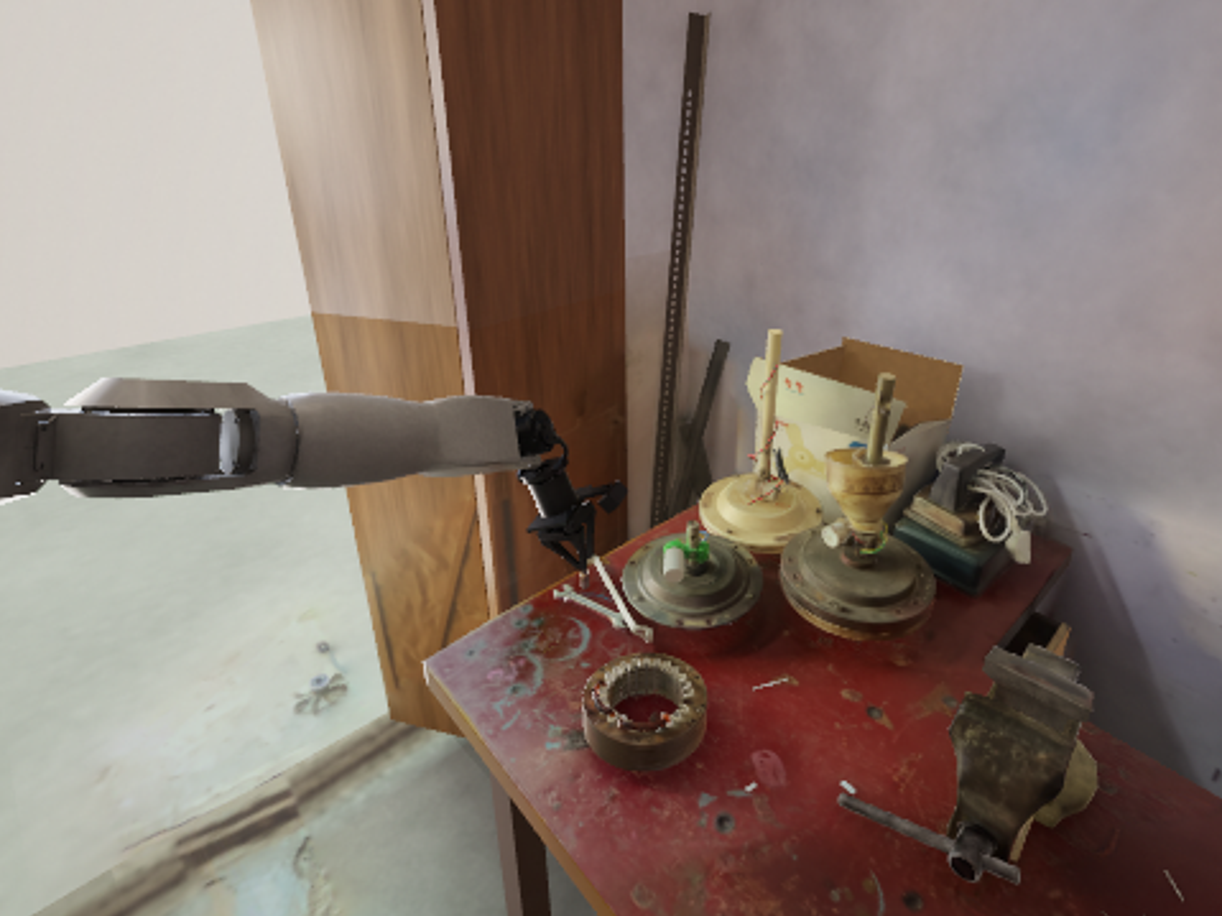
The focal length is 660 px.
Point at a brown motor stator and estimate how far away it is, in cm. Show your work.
Position in the image: (664, 748)
Opposite edges: (584, 711), (706, 711)
Size in the image = 706 - 584 = 122 px
Real size: about 13.8 cm
Distance from the camera = focal length * real size / size in the image = 660 * 13.8 / 122 = 74.7 cm
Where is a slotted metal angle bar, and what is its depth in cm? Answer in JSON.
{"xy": [695, 47], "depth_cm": 152.0}
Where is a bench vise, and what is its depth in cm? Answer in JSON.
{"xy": [1047, 784], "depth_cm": 58.0}
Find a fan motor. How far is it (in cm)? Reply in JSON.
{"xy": [855, 590], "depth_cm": 89.9}
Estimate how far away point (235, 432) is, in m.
0.64
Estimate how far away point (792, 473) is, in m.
1.22
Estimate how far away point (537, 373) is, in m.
1.38
